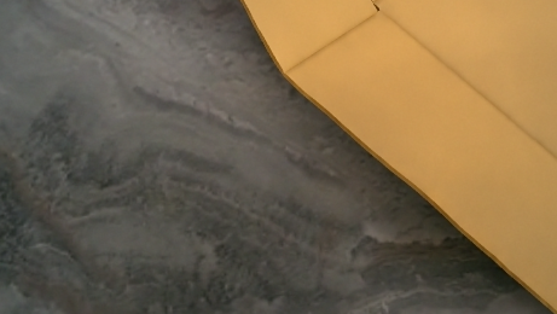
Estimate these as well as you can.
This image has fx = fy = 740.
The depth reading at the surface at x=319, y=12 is 173 mm.
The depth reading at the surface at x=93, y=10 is 202 mm.
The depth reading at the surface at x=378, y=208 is 185 mm.
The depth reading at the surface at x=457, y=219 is 152 mm.
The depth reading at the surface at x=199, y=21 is 201 mm.
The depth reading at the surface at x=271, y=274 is 180 mm.
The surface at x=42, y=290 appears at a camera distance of 178 mm.
